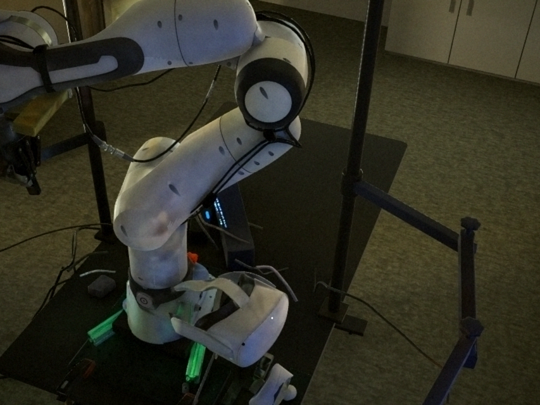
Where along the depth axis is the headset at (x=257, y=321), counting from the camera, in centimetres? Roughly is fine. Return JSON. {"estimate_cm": 122}
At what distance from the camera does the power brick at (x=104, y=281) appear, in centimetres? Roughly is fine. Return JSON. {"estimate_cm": 158}
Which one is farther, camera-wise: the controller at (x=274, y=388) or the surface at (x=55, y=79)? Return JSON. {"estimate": "controller at (x=274, y=388)"}
